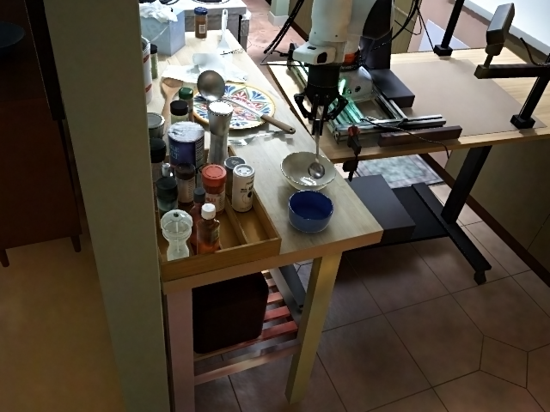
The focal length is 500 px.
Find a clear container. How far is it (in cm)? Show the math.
Position in the image: (176, 225)
Endpoints: (164, 236), (191, 231)
Size in pixels = √((191 - 164)² + (236 - 231)²) = 27 px
True size ≈ 5.5 cm
Distance = focal length × true size / size in pixels = 500 × 5.5 / 27 = 101.9 cm
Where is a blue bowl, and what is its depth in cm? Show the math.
Position in the image: (306, 202)
Endpoints: (288, 211), (333, 211)
Size in pixels = 333 - 288 = 45 px
True size ≈ 10.9 cm
Distance = focal length × true size / size in pixels = 500 × 10.9 / 45 = 121.1 cm
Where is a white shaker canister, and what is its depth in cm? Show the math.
Position in the image: (238, 196)
Endpoints: (241, 212), (244, 164)
Size in pixels = √((244 - 241)² + (212 - 164)²) = 48 px
True size ≈ 11.9 cm
Distance = focal length × true size / size in pixels = 500 × 11.9 / 48 = 124.0 cm
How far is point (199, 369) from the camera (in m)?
1.49
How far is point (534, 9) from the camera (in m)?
2.45
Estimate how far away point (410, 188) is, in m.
2.71
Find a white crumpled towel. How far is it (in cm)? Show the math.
Position in the image: (180, 73)
Endpoints: (166, 68), (238, 68)
Size in pixels = 238 - 166 = 72 px
True size ≈ 24.5 cm
Distance = focal length × true size / size in pixels = 500 × 24.5 / 72 = 170.1 cm
